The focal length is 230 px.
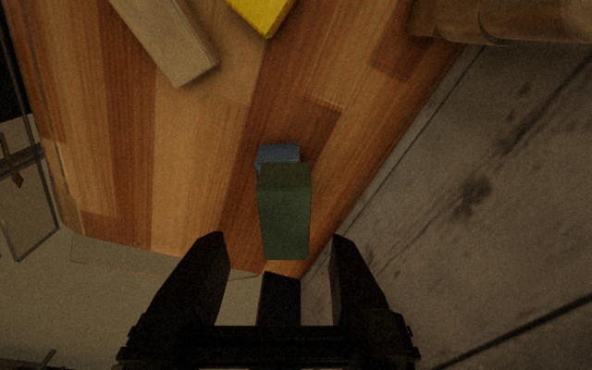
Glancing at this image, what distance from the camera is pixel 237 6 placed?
0.099 meters

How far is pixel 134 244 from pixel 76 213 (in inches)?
2.21

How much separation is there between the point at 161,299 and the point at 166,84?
0.127m

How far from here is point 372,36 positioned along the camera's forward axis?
128 mm

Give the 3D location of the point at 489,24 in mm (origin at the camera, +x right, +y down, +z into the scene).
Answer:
(62, -52, 72)

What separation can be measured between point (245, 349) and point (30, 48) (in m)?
0.203

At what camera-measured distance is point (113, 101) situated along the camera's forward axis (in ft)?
0.493

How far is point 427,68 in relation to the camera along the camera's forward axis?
138 mm

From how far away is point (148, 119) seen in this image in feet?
0.516

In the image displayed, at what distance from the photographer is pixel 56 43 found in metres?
0.132

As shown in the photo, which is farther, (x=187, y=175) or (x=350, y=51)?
(x=187, y=175)

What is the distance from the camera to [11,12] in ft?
0.406

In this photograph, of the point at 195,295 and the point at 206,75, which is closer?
the point at 195,295

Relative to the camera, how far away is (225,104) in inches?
5.93

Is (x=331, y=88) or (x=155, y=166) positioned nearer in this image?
(x=331, y=88)

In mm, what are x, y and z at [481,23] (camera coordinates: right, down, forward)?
(62, -54, 76)

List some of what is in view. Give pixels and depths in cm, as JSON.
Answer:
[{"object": "blue block", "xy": [285, 148], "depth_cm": 15.7}, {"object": "rectangular wooden block", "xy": [167, 46], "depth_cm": 11.9}, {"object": "green arch block", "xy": [289, 180], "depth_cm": 12.4}]
